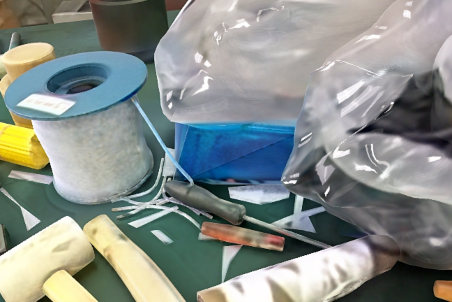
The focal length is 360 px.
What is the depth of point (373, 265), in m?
0.31
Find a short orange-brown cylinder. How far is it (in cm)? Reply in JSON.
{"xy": [256, 241], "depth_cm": 36.4}
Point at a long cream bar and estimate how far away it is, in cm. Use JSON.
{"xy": [148, 281], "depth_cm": 32.2}
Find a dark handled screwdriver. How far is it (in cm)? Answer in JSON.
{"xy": [202, 201], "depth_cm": 40.4}
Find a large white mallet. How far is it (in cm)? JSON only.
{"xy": [54, 261], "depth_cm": 33.0}
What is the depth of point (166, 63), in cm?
40.7
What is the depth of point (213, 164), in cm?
41.8
